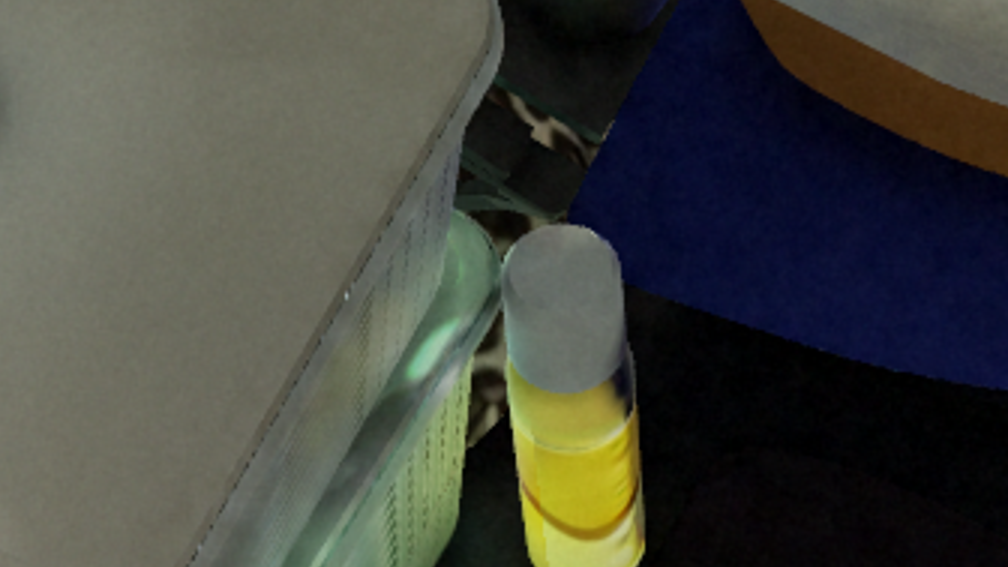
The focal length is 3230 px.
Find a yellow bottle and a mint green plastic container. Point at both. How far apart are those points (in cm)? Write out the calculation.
Yellow bottle: at (583, 487), depth ≈ 99.8 cm
Mint green plastic container: at (391, 418), depth ≈ 94.2 cm
Offset in the image plane ≈ 6.4 cm
Depth offset = 99.8 − 94.2 = 5.6 cm
Total distance = √(offset in the image plane² + depth offset²) = √(6.4² + 5.6²) = 8.5 cm
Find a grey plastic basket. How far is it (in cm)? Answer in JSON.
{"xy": [373, 307], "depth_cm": 88.0}
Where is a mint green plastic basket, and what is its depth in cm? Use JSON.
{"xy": [400, 520], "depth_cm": 99.8}
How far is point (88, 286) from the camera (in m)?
0.82
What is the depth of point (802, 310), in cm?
105.6
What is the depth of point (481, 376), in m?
1.08
